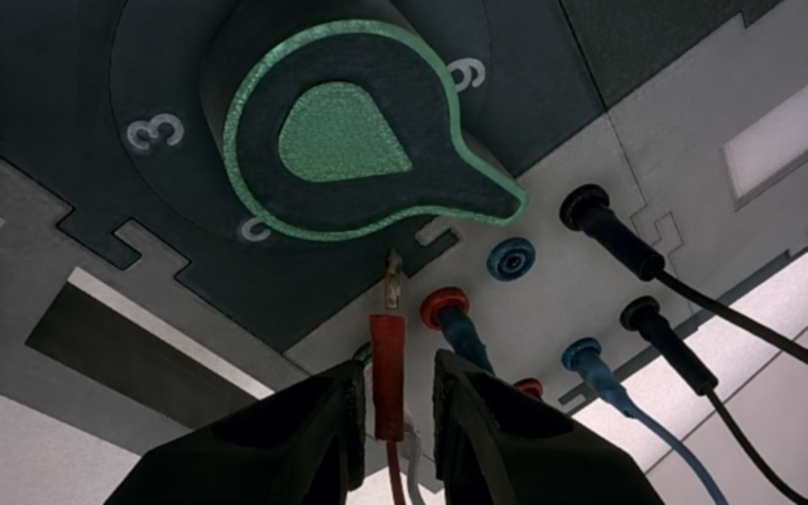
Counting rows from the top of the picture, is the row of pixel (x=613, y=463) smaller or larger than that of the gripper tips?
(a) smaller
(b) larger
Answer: b
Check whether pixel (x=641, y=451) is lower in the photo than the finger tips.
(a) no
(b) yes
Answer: b
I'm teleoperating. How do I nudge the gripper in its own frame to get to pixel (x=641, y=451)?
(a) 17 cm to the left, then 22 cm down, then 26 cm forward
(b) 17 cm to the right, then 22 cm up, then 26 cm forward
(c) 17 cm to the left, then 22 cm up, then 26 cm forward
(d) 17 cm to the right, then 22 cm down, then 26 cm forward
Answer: d
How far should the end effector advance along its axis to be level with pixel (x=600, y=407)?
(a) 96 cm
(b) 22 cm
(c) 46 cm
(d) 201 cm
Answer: b
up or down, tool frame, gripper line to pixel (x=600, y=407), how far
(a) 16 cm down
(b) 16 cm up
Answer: a
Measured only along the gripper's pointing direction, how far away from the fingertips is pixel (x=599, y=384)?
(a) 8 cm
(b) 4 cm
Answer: b
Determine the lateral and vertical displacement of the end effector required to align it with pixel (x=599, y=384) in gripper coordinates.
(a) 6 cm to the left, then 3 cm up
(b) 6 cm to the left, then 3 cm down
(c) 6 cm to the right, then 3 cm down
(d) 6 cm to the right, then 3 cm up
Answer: c
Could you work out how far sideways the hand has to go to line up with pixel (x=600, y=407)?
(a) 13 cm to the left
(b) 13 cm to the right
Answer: b
